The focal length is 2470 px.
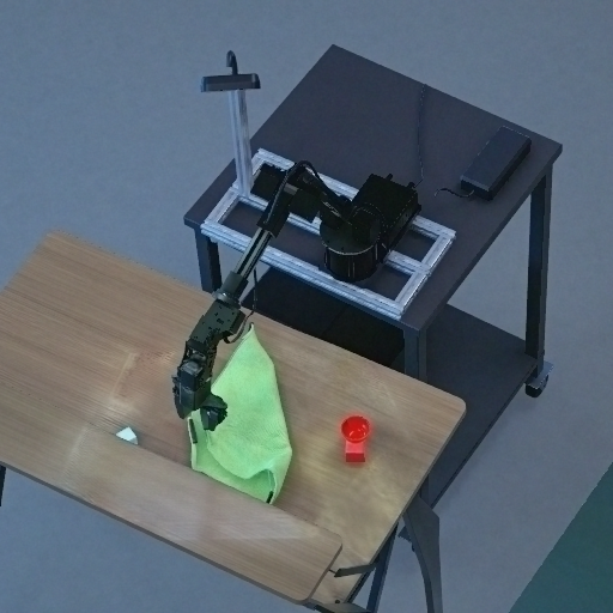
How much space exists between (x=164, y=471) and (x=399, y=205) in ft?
2.142

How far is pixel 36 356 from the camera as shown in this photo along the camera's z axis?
13.188 ft

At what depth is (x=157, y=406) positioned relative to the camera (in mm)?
3946

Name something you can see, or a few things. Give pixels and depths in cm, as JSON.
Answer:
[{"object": "red bowl", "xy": [359, 428], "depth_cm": 385.9}, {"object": "power supply brick", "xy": [479, 175], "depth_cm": 415.1}]

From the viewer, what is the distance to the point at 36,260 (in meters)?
4.143

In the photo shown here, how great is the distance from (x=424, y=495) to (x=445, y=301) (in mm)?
511

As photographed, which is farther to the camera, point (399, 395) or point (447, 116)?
point (447, 116)

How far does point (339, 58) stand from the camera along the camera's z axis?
14.373 ft

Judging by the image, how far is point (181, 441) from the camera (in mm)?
3903

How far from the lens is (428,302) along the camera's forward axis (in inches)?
158.86

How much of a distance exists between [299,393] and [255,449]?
0.434 feet

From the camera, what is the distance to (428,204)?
416.4 cm

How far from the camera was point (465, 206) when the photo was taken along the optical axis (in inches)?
163.64

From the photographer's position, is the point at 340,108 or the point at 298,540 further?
the point at 340,108

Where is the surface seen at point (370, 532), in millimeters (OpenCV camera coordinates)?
(98, 346, 3782)

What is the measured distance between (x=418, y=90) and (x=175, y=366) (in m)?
0.709

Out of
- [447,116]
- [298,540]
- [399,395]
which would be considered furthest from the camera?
[447,116]

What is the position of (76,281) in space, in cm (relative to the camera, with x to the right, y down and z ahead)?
(-38.4, -4.1, 411.1)
